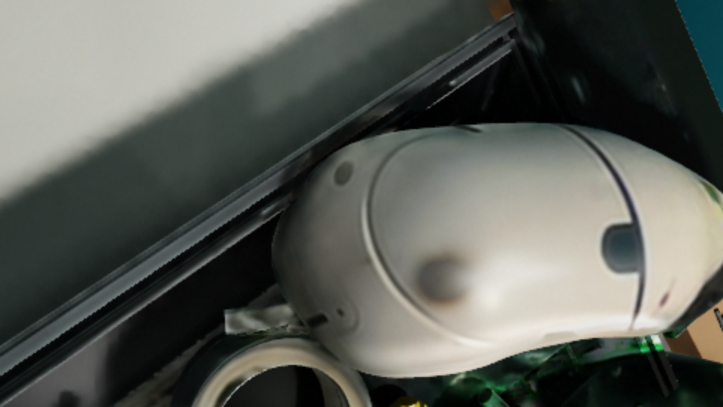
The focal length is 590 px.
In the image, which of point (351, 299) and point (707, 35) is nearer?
point (351, 299)

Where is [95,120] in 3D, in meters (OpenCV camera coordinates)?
(-0.072, -0.022, 0.159)

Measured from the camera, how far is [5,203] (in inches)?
5.90

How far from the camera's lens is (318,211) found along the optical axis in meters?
0.13

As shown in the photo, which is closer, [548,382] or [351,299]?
[351,299]

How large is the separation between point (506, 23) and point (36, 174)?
0.440 ft

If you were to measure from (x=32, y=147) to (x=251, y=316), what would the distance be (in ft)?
0.24

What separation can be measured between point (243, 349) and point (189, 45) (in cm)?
8.8

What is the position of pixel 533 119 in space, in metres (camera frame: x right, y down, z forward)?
(0.052, -0.025, 0.176)

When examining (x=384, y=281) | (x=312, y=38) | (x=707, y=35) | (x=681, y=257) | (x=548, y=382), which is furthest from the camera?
(x=707, y=35)

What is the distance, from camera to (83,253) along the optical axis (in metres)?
0.16

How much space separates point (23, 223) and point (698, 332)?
0.25 metres

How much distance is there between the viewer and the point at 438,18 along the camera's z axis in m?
0.21

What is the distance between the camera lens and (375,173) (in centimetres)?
13.2

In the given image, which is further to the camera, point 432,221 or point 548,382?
point 548,382

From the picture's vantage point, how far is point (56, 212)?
0.15 m

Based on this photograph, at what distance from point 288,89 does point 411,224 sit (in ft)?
0.25

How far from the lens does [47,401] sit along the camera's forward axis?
0.15 m

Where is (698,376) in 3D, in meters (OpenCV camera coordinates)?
(0.117, 0.060, 0.204)

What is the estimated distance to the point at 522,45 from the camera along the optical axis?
0.561 ft

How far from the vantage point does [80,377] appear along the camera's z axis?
0.500 feet

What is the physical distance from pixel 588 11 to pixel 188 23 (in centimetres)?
11.8

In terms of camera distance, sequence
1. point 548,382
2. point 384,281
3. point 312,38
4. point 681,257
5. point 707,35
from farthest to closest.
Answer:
point 707,35
point 548,382
point 312,38
point 681,257
point 384,281
